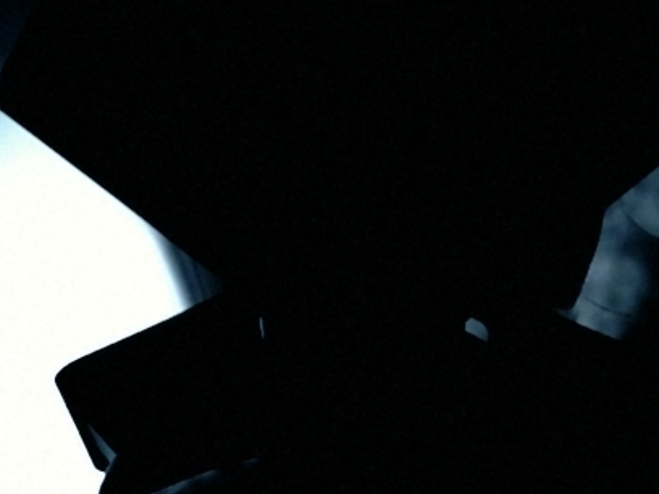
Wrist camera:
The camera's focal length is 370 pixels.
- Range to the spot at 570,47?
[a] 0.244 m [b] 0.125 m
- [b] 0.125 m
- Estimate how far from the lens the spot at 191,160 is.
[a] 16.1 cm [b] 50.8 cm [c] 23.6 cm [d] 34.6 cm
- [a] 16.1 cm
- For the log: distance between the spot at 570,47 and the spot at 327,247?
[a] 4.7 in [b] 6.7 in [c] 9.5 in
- [a] 4.7 in
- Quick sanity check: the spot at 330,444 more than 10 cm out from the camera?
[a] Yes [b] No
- [b] No
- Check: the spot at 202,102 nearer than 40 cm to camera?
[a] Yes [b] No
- [a] Yes
